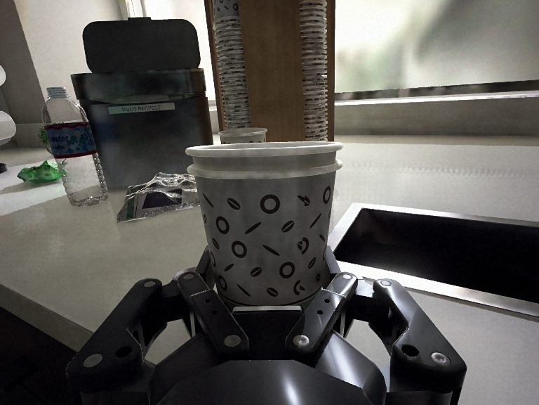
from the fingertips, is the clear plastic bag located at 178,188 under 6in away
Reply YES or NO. NO
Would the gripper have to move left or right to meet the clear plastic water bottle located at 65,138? left
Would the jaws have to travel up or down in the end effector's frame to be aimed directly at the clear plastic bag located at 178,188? down
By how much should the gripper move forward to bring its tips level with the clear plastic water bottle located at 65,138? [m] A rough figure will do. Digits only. 0.29
